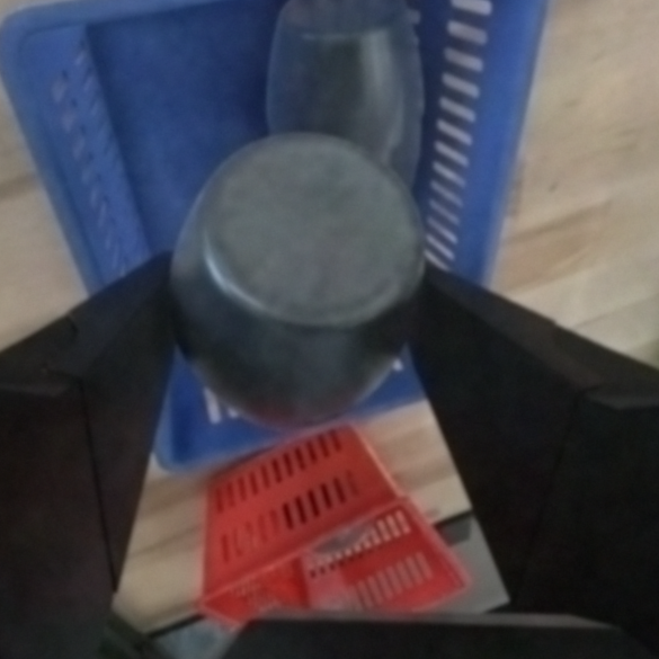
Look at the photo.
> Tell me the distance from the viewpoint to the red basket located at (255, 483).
Somewhere near 32.4cm.
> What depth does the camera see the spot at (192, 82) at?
I'd estimate 14.1cm.
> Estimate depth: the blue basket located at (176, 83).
That's 13.9cm.
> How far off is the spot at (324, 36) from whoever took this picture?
Approximately 11.0cm.
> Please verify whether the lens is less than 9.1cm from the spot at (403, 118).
no
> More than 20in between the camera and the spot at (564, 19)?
no
